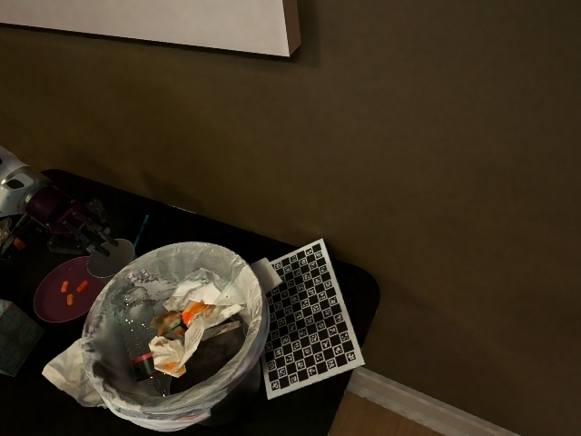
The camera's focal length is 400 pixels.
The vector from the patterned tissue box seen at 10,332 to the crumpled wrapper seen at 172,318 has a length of 0.431 m.
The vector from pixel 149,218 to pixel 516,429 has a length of 1.227 m.
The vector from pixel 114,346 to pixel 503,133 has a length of 0.652 m.
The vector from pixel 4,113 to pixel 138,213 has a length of 0.561 m.
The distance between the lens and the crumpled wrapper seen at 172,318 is 0.668 m.
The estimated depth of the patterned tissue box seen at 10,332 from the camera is 0.836 m.
